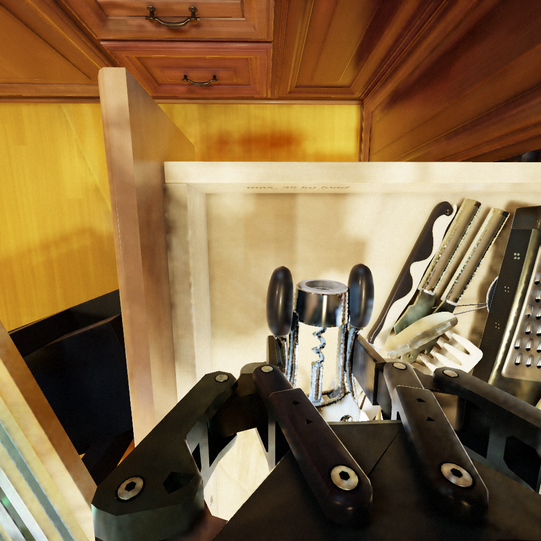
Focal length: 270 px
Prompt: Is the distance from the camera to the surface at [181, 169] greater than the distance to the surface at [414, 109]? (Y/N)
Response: N

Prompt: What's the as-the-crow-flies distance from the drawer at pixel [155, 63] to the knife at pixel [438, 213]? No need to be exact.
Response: 76 cm

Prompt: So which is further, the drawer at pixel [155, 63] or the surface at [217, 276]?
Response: the drawer at pixel [155, 63]

